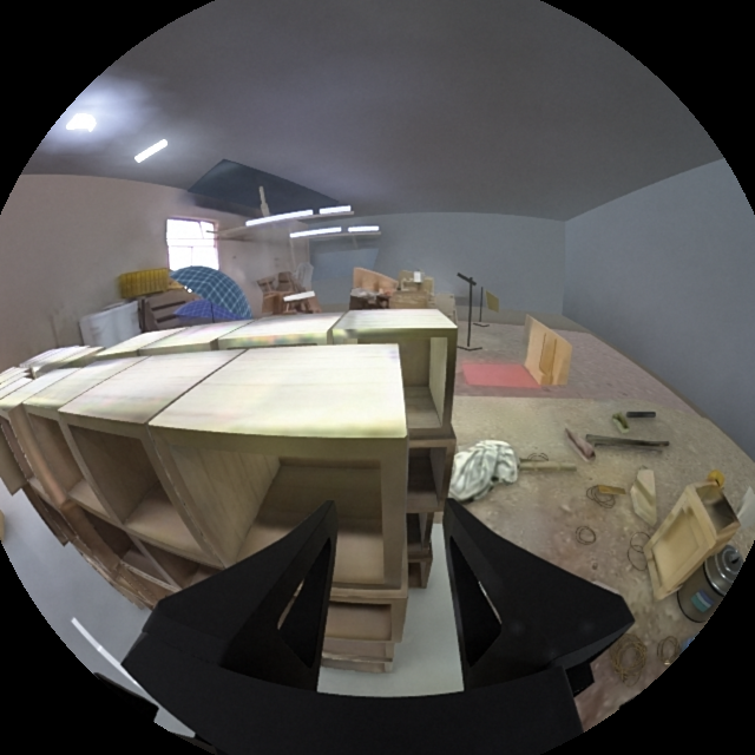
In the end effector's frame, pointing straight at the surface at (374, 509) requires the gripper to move down.
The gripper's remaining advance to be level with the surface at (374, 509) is 3 centimetres.
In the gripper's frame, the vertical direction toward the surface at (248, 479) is down.
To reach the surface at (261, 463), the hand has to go left.
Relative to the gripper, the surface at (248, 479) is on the left.
